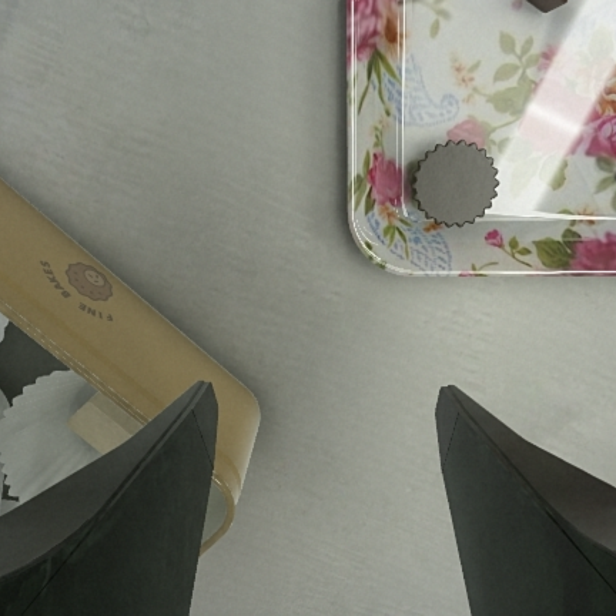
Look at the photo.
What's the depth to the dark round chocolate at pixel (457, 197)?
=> about 8.7 in
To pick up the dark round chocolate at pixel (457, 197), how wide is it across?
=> about 1.1 in
